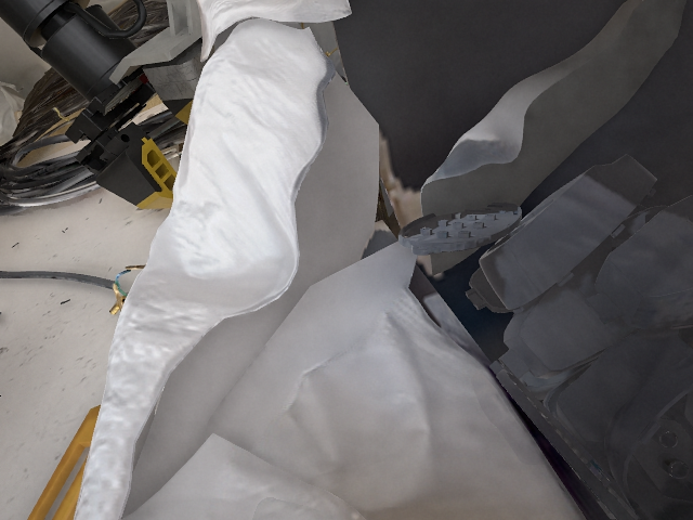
> Please estimate how far the dark grey cable at [65, 276] lies from the spot at pixel [92, 164].
90 mm
> How far is it from the spot at pixel [406, 93] over to the spot at pixel [157, 255]?
189 mm
> Work out how far the dark grey cable at [65, 276] is from the camera's viewpoint.
348 mm
> Give the depth of the spot at pixel [342, 89] relative to the camera.
265 mm
> How far from the camera would you say the spot at pixel [83, 190] is?
446 mm
> Give the depth of the spot at pixel [92, 164] relative to the camera.
344 mm
> Measured from the camera, is the spot at pixel [663, 176] farther than the spot at pixel [406, 93]? Return a boolean.
True
